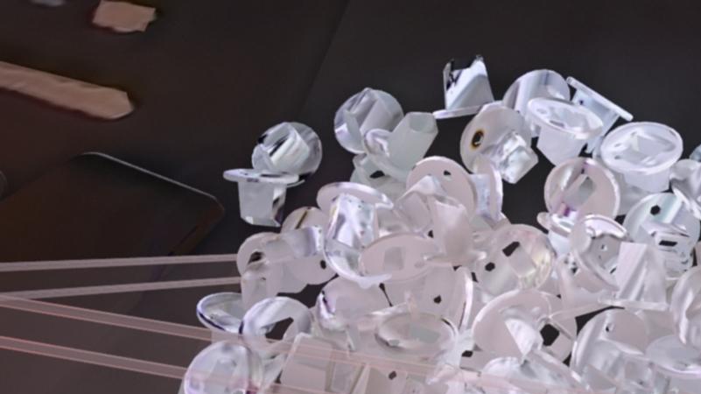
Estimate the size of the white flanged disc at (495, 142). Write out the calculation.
Actual size ~ 3.3 cm
Edges: (487, 109), (505, 180)
Size in pixels = sqrt((505 - 487)**2 + (180 - 109)**2) = 73 px
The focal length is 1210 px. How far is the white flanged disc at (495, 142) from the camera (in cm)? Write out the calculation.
Depth = focal length * actual size / size in pixels = 1210 * 3.3 / 73 = 54.7 cm
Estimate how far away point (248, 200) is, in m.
0.547
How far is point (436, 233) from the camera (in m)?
0.491
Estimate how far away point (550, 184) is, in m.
0.517
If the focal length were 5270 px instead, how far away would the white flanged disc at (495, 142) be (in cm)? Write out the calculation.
Depth = focal length * actual size / size in pixels = 5270 * 3.3 / 73 = 238.2 cm
